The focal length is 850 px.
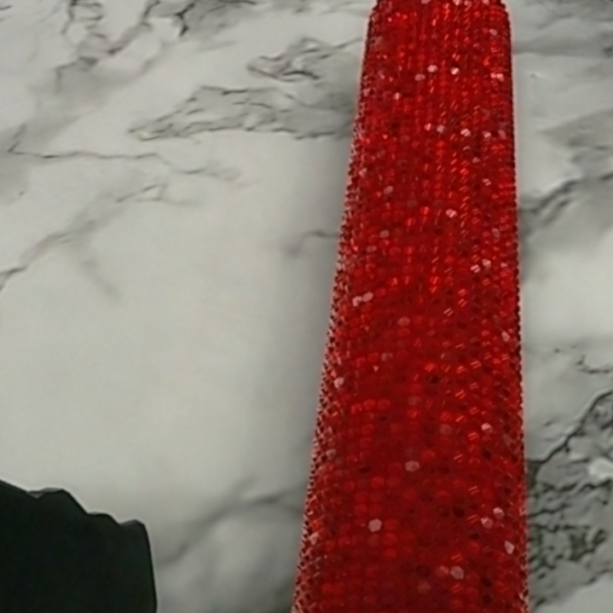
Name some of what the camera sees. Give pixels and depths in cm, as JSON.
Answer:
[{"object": "red microphone", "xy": [414, 317], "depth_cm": 15.6}]

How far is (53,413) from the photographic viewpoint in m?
0.194

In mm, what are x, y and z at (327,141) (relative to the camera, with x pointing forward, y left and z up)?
(241, -6, 46)

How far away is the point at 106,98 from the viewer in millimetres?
249

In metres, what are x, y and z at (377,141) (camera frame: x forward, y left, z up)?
(0.192, -0.016, 0.037)

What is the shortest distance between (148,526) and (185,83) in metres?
0.133

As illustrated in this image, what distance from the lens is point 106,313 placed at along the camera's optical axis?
0.209 m

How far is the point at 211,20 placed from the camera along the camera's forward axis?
10.58 inches

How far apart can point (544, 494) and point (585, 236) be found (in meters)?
0.075

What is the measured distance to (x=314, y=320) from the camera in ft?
0.681

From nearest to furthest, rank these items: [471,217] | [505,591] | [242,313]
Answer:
[505,591] < [471,217] < [242,313]

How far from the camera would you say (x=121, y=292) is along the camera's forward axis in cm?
21.2

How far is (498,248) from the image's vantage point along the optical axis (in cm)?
17.1

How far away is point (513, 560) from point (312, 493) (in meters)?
0.037

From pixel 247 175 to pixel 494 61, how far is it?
0.071 meters

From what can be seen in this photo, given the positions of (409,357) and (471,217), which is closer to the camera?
(409,357)

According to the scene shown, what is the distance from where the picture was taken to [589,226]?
8.83 inches
